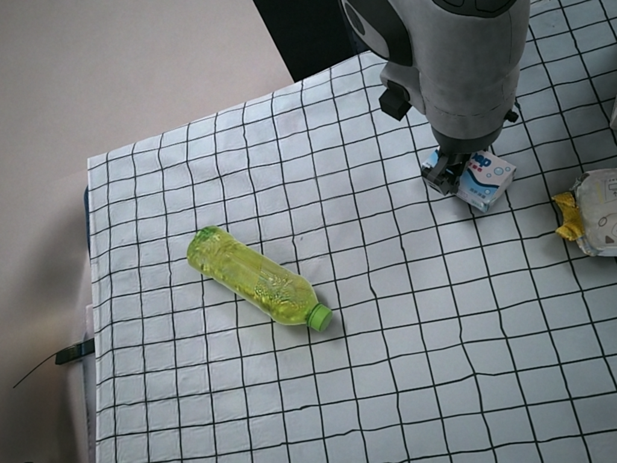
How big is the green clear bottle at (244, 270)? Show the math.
Physical size ≈ 18.8 cm
Edge pixels: (193, 237), (311, 313)
Size in the image = √((311 - 193)² + (313 - 237)²) = 140 px
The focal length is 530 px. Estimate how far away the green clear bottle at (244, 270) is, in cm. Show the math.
Distance = focal length · physical size / size in the image = 530 · 18.8 / 140 = 71.2 cm
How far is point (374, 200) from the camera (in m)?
0.73
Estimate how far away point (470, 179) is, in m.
0.67
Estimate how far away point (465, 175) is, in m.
0.67
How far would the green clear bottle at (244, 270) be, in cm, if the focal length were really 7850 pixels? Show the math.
Distance = focal length · physical size / size in the image = 7850 · 18.8 / 140 = 1054.1 cm
